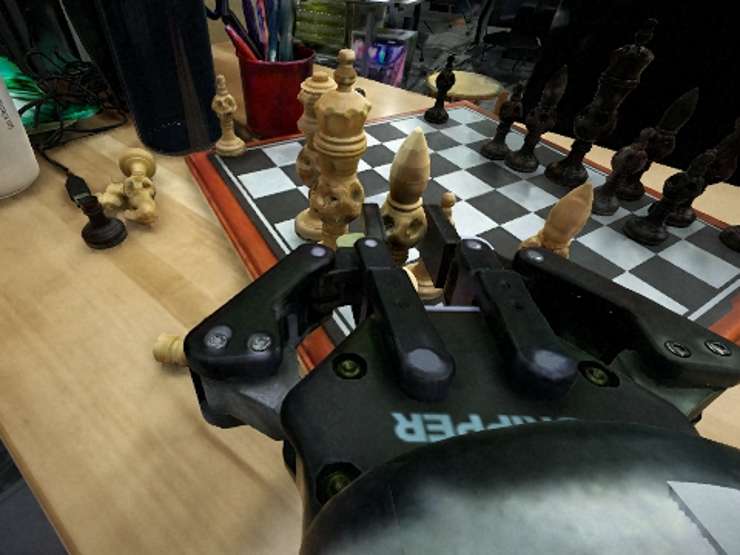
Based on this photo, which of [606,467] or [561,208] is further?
[561,208]

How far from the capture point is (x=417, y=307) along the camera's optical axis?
0.294 feet

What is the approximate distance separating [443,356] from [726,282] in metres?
0.307

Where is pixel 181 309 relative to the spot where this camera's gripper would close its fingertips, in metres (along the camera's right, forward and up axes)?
(-0.136, 0.053, -0.047)

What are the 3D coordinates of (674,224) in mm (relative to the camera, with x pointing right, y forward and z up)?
(241, 322, 43)

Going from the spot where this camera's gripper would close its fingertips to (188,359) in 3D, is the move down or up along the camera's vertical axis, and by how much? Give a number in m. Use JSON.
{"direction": "down", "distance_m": 0.044}

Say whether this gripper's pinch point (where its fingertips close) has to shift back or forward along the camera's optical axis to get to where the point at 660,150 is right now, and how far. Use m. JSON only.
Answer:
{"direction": "forward", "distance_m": 0.148}

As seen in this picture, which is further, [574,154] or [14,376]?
[574,154]

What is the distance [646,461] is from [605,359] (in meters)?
0.081

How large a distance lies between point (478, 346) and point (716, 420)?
21.8 centimetres

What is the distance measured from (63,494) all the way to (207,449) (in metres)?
0.062

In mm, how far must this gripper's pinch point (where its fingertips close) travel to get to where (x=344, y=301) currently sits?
59

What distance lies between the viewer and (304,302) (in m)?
0.119

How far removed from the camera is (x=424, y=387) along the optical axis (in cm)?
7.2

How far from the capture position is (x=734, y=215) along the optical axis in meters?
0.393

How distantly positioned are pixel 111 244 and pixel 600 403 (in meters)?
0.299

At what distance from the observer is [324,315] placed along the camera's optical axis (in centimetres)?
12.4

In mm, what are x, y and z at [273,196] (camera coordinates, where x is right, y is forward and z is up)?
(-82, 291, 68)

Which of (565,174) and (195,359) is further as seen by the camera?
(565,174)

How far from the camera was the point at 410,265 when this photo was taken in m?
0.232

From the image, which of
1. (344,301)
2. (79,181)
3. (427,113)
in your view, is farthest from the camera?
(427,113)

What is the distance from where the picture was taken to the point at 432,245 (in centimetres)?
15.2

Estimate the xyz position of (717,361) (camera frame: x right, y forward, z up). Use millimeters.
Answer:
(77, 92, -19)

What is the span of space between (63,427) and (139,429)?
3.7cm

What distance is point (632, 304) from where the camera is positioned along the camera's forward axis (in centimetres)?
10.6

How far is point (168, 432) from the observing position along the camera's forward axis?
16.9 cm

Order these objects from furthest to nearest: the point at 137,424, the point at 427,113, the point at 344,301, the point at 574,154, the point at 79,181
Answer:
the point at 427,113
the point at 574,154
the point at 79,181
the point at 137,424
the point at 344,301
